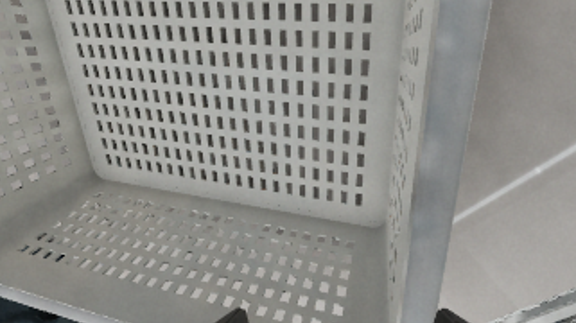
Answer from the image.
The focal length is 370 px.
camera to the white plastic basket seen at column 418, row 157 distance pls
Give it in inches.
4.7 in
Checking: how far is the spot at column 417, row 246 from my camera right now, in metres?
0.128 m
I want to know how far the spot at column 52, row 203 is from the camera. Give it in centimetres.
32.7 cm
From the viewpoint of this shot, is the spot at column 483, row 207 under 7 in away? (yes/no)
No
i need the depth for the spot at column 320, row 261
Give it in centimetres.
23.8 cm
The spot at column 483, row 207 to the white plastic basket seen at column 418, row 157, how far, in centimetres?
13.4 cm
